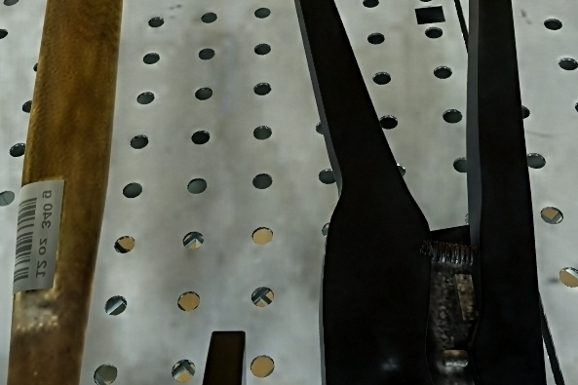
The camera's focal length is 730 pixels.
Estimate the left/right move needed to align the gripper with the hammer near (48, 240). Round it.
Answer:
0.10 meters to the left, more or less.
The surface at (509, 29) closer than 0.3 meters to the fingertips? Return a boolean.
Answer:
True
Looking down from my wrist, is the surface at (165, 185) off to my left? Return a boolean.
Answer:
True
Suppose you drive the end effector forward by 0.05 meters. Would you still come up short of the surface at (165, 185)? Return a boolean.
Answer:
True
